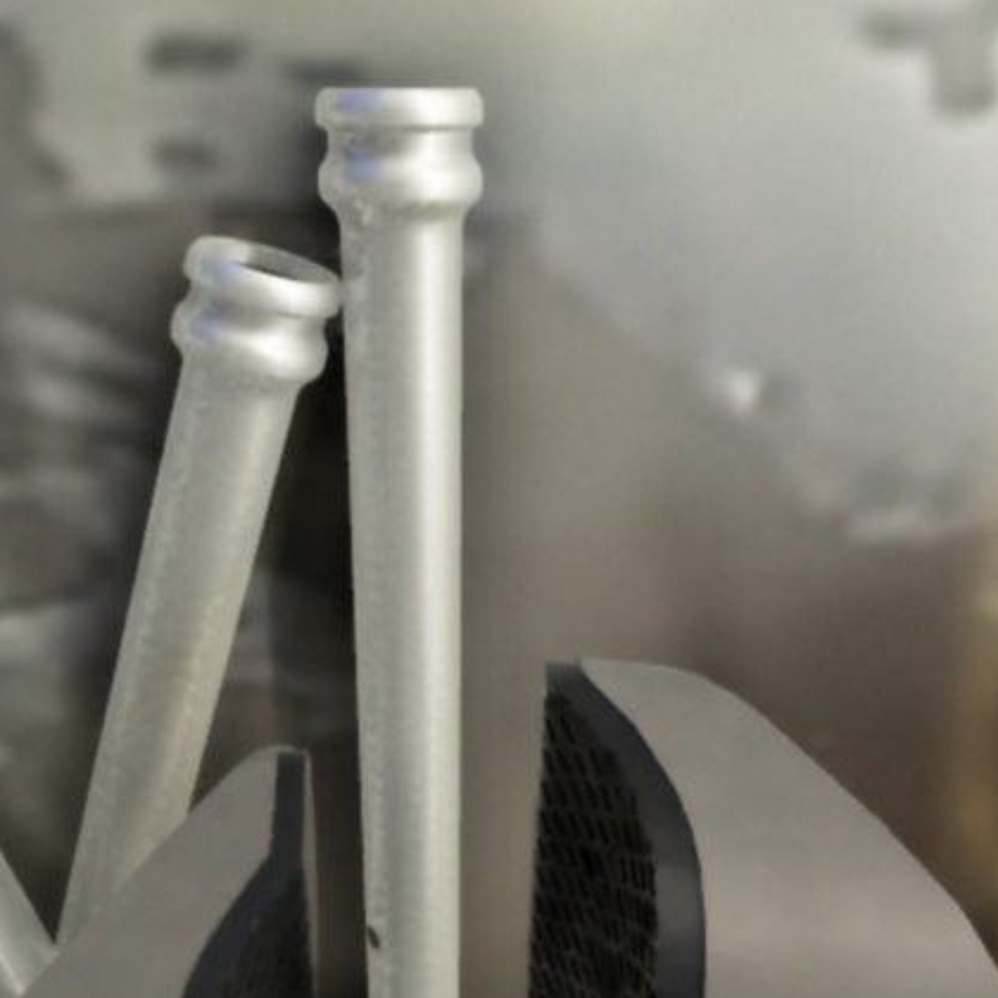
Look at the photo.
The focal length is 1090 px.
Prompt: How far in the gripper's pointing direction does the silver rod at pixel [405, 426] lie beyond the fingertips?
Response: About 0.6 in along the axis.

